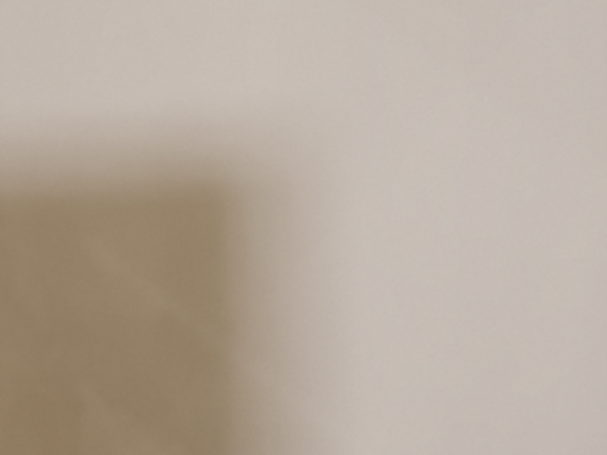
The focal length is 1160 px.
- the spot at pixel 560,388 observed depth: 8.4 centimetres
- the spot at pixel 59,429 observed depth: 10.5 centimetres
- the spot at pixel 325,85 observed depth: 7.9 centimetres
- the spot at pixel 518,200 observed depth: 7.8 centimetres
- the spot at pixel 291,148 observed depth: 8.3 centimetres
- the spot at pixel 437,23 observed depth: 7.4 centimetres
